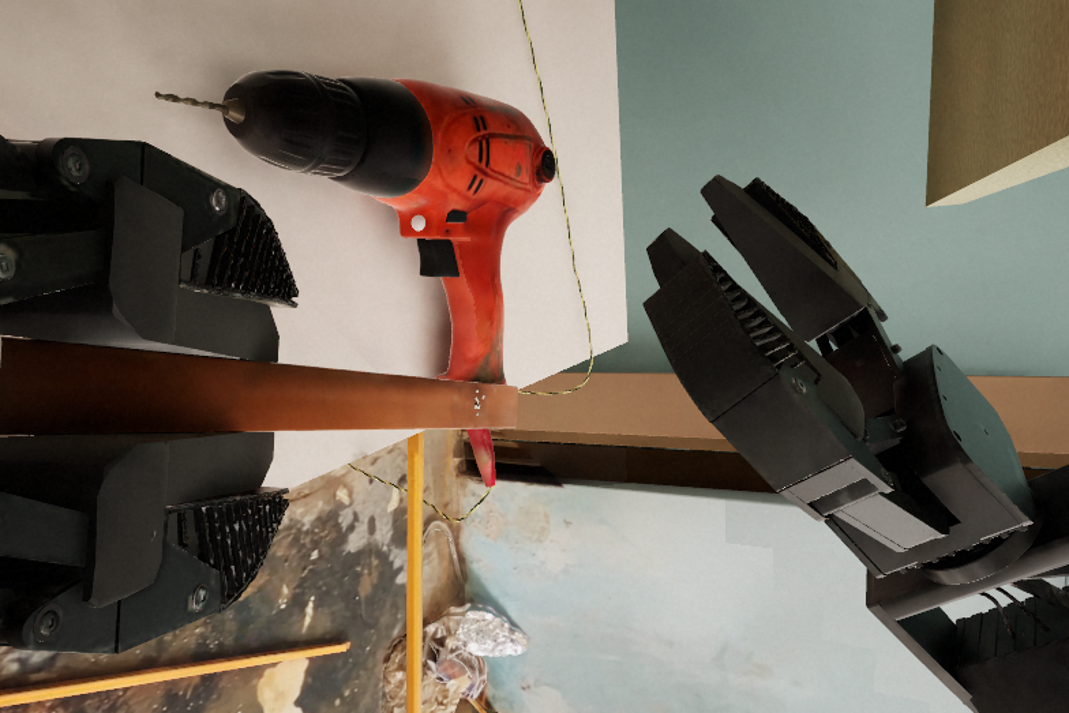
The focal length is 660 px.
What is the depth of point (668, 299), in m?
0.208
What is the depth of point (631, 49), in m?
1.392
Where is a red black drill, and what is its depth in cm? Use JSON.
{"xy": [377, 131], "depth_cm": 30.7}
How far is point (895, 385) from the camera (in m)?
0.259
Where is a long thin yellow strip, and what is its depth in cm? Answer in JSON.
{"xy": [8, 697], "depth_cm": 69.2}
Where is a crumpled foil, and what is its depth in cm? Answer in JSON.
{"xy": [472, 638], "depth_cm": 139.3}
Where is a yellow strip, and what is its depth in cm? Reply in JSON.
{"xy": [412, 577], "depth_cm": 50.1}
